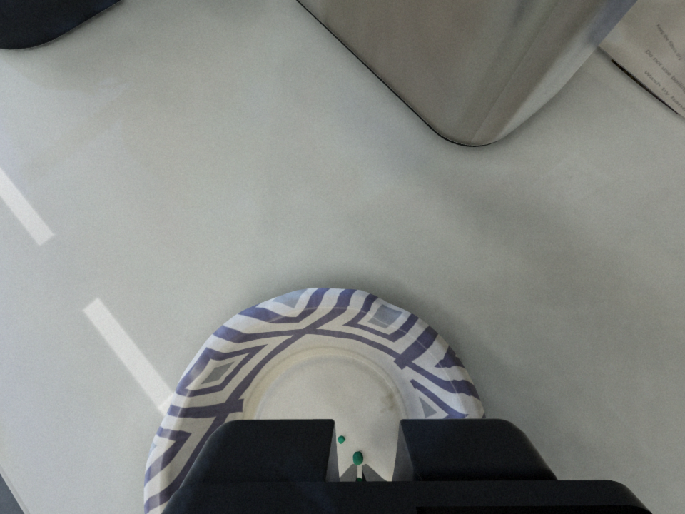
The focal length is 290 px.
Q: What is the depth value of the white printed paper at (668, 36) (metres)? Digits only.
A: 0.207
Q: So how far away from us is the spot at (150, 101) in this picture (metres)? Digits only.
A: 0.216
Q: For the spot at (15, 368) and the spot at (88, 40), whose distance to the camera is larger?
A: spot at (88, 40)
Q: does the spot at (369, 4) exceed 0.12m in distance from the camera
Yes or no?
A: yes
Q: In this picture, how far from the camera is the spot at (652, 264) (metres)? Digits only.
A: 0.171
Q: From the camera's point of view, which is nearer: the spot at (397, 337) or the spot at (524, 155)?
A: spot at (397, 337)
